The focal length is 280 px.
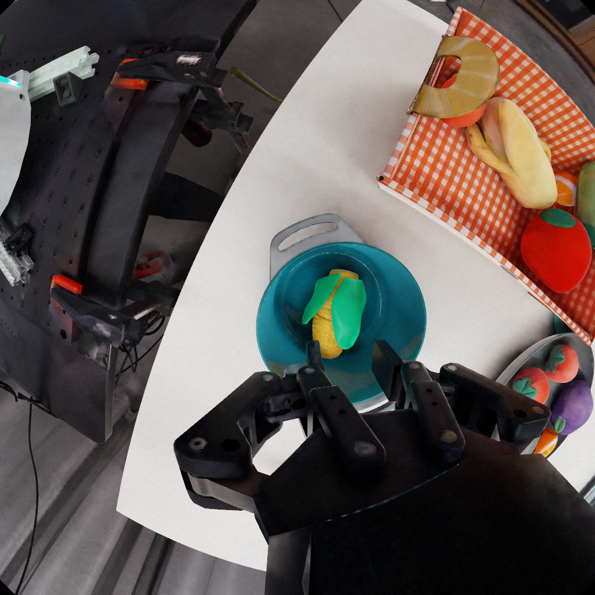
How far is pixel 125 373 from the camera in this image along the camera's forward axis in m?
1.139

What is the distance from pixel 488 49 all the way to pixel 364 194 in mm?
162

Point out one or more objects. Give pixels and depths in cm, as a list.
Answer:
- yellow plush banana (523, 172): 17.2 cm
- purple plush fruit (580, 398): 22.7 cm
- yellow corn (336, 330): 21.9 cm
- red plush fruit (551, 258): 17.4 cm

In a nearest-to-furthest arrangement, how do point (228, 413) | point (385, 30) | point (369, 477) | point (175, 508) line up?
point (369, 477) < point (228, 413) < point (385, 30) < point (175, 508)

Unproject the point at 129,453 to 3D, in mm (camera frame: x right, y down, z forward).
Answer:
(-239, 222, 310)

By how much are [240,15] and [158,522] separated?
0.718 m

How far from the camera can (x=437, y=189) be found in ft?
0.731

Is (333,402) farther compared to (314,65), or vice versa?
(314,65)

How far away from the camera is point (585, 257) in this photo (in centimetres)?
15.4

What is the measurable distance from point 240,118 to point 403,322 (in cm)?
25.1

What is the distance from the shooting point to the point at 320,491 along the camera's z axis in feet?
0.193

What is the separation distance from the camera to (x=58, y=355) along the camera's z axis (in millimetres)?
234

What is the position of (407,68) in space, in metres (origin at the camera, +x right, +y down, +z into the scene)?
(0.110, -0.229, 0.202)

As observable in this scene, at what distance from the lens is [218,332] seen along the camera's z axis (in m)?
0.265

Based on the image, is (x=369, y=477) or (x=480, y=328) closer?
(x=369, y=477)

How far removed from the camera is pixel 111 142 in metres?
0.176

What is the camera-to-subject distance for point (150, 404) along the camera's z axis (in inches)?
11.30

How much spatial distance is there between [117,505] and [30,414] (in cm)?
23.0
